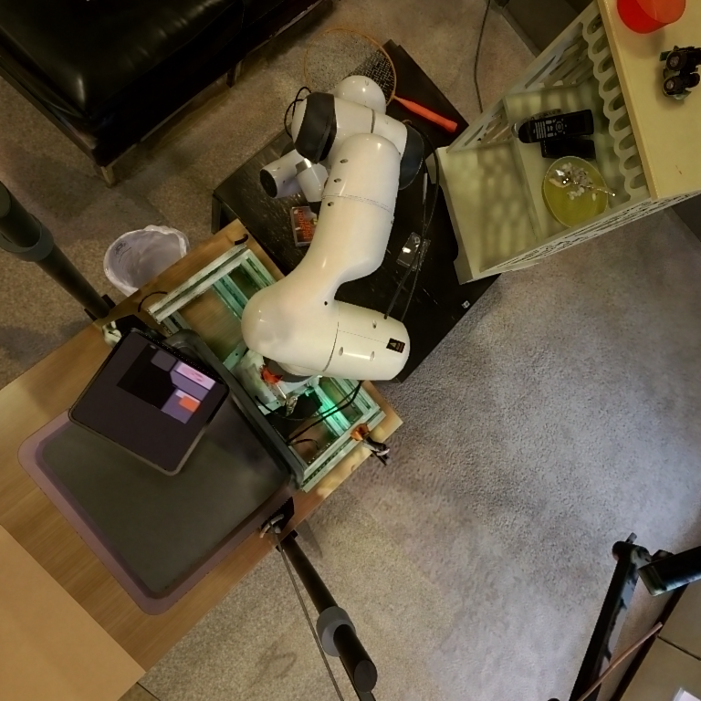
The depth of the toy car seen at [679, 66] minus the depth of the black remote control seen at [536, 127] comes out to -0.3 m.
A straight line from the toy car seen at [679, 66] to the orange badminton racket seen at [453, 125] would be 0.8 m long.
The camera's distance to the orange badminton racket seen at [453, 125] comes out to 1.6 m.
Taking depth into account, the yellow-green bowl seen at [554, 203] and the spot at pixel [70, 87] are 1.3 m apart.
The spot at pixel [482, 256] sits 1.5 m from the camera.
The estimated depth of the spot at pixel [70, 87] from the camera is 1.4 m.
